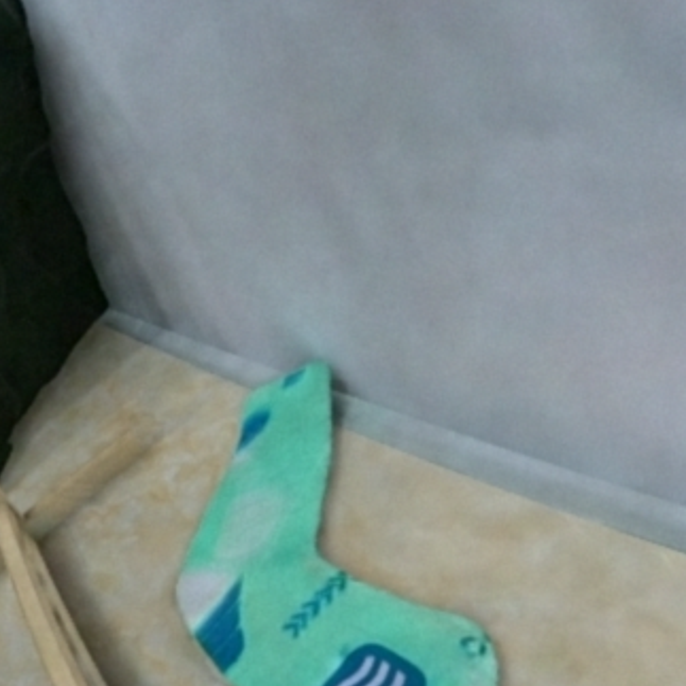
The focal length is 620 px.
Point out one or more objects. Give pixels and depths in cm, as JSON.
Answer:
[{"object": "green sock", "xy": [262, 627], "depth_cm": 32.4}]

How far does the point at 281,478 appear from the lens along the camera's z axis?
1.385ft

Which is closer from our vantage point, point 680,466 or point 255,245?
point 680,466

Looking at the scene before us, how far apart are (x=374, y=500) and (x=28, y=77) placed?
1.896 ft

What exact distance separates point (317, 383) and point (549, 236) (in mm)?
260

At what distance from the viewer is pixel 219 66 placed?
37.1 centimetres

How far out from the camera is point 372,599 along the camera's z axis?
0.317 metres

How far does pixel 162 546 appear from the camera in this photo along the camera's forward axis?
421 mm

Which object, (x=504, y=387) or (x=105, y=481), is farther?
(x=105, y=481)

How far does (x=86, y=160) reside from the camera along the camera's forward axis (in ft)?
2.081

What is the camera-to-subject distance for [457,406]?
0.406m

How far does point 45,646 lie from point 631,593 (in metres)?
0.328

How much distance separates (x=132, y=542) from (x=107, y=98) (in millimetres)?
378

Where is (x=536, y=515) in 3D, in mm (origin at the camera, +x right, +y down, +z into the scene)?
(109, 99, 333)

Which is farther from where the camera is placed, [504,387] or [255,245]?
[255,245]

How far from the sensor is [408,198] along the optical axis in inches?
12.71

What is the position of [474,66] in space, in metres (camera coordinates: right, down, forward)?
(0.053, -0.120, 0.245)

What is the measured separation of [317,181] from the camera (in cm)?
37.0
